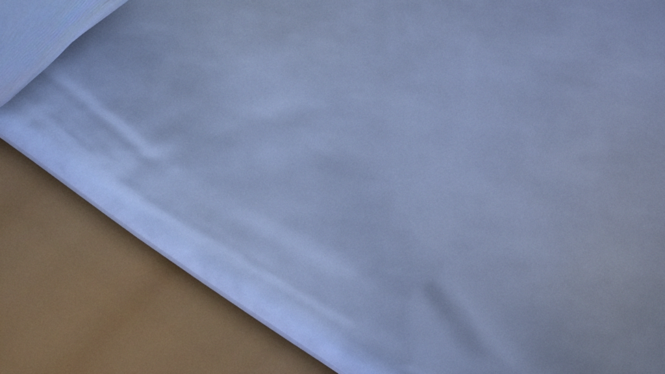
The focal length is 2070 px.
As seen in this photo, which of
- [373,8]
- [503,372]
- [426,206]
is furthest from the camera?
[373,8]

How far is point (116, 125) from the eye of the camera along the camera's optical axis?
468 millimetres

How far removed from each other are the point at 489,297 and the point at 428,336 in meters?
0.02

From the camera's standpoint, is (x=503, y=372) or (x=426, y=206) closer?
(x=503, y=372)

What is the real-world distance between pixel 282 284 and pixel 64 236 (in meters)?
0.05

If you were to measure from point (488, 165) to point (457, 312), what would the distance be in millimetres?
45

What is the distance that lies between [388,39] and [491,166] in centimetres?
4.5

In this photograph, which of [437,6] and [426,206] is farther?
[437,6]

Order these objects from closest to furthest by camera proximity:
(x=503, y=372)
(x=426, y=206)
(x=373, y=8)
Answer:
(x=503, y=372), (x=426, y=206), (x=373, y=8)

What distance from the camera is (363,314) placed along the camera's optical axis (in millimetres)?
440

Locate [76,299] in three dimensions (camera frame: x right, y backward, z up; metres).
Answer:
(-0.055, -0.447, -0.024)

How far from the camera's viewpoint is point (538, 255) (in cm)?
45.8

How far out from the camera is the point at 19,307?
17.47 inches

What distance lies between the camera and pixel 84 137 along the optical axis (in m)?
0.46

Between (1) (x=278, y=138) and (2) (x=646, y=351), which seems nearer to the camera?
(2) (x=646, y=351)

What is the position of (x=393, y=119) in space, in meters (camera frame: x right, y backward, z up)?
(0.014, -0.481, 0.016)

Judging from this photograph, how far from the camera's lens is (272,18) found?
49.9 cm

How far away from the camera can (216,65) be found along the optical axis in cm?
48.6

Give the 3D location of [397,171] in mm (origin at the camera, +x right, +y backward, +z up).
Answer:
(15, -470, 3)

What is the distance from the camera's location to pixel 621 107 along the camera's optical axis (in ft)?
1.62

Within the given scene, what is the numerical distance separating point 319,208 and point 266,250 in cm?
1.8

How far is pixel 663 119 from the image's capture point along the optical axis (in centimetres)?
49.2

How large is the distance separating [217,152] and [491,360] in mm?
80
